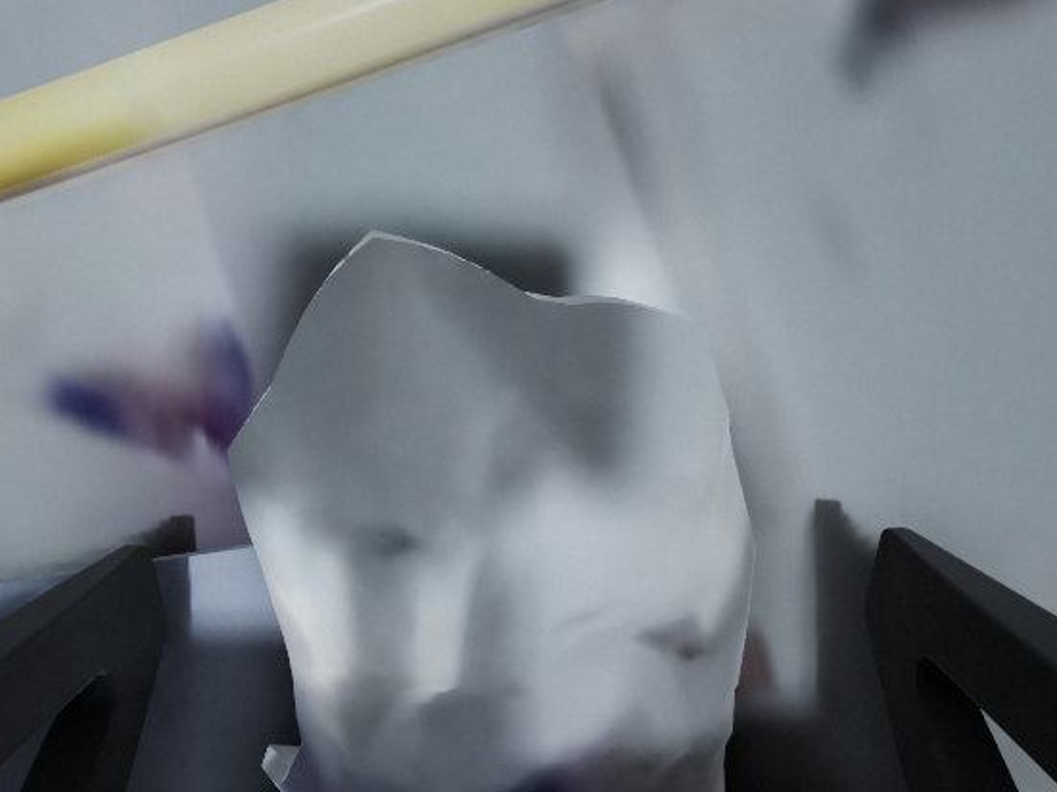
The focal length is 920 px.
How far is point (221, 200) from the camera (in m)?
0.133
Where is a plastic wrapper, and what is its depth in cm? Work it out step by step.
Position in the image: (572, 465)
Opposite edges: (241, 511), (747, 511)
Size in pixels = 747 - 241 = 506 px
Physical size: about 5.7 cm
Depth = focal length * physical size / size in pixels = 920 * 5.7 / 506 = 10.4 cm
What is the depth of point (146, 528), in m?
0.132
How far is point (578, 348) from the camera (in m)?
0.094
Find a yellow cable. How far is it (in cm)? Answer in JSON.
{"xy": [231, 56], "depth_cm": 12.4}
